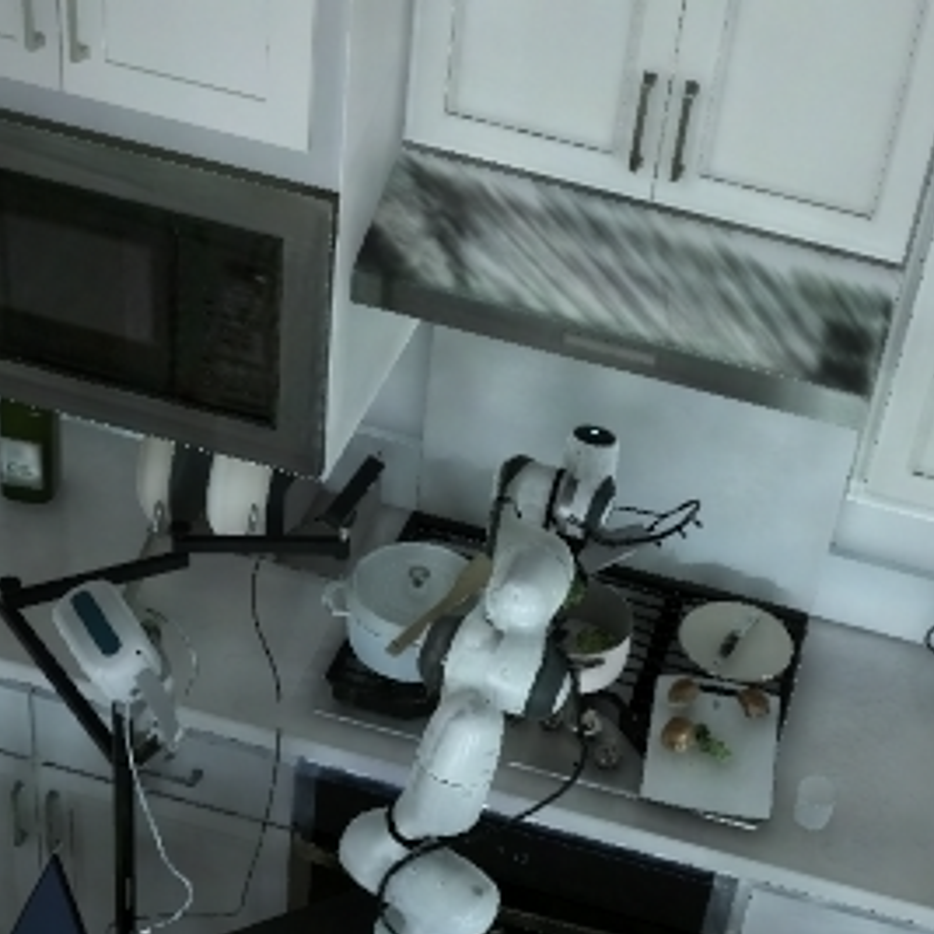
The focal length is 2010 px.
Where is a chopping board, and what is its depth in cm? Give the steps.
Position in the image: (732, 799)
Endpoints: (647, 738), (776, 757)
Span in the image = √((776 - 647)² + (757 - 738)²) = 130 px
True span ≈ 21.7 cm
Distance = focal length × true span / span in the image = 2010 × 21.7 / 130 = 335.5 cm
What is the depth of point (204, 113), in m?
2.655
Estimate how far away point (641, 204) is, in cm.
293.0
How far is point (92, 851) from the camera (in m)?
3.607
